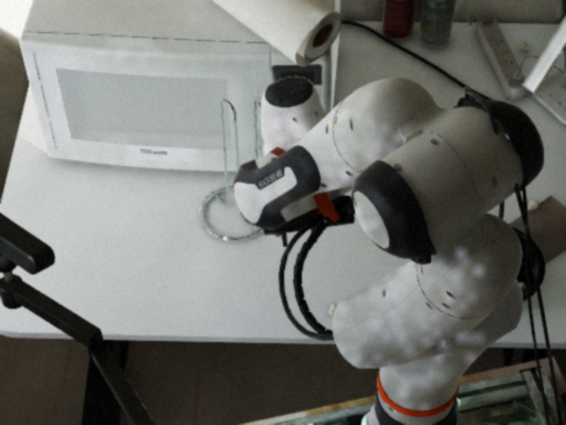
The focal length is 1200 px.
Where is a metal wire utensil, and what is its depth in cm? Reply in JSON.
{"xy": [205, 225], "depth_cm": 216.0}
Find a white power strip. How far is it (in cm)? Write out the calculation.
Pixel: (496, 44)
Edges: (490, 63), (511, 53)
Span in the image = √((511 − 490)² + (63 − 53)²) = 23 px
Physical span ≈ 4.7 cm
Depth = focal length × physical span / span in the image = 1200 × 4.7 / 23 = 245.2 cm
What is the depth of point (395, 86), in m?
1.32
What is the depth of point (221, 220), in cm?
217.6
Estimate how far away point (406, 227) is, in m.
1.23
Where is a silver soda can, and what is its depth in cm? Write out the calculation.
Pixel: (443, 16)
Edges: (421, 21), (452, 24)
Span in the image = √((452 − 421)² + (24 − 21)²) = 31 px
Physical span ≈ 6.4 cm
Depth = focal length × physical span / span in the image = 1200 × 6.4 / 31 = 247.7 cm
